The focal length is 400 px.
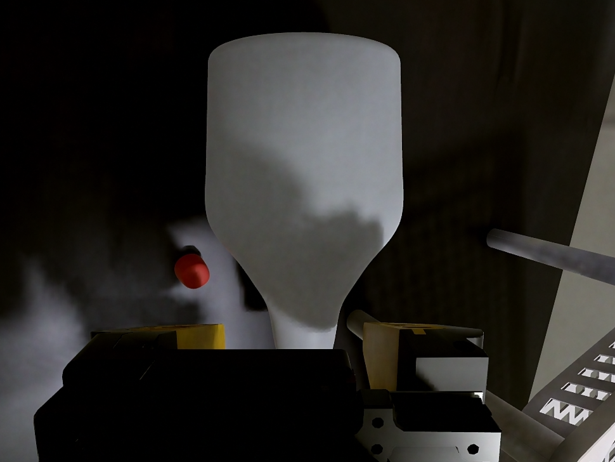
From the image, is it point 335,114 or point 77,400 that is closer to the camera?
point 77,400

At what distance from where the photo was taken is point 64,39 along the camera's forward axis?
0.545 feet

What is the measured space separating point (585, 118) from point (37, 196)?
0.430 m

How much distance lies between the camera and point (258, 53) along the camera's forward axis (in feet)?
0.465

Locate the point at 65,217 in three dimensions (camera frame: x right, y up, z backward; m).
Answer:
(-0.109, 0.006, -0.181)

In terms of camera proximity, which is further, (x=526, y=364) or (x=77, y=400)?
(x=526, y=364)

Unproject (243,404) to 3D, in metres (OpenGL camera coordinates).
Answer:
(-0.014, -0.039, -0.090)

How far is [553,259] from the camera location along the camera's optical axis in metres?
0.288

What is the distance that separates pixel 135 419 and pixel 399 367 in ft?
0.248

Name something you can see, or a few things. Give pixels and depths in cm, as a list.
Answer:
- small red cap [193, 278]: 20.2 cm
- white bottle [291, 183]: 14.5 cm

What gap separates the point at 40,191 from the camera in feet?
0.571

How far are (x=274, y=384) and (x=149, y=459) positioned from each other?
0.032 metres

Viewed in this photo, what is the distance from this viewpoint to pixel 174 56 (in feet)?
0.617

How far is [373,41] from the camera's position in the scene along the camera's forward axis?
14.8 centimetres

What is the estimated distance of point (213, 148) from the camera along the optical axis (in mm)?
161

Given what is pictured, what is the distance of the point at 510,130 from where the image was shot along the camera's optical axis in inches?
12.60

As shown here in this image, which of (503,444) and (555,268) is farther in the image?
(555,268)

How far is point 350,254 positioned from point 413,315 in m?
0.175
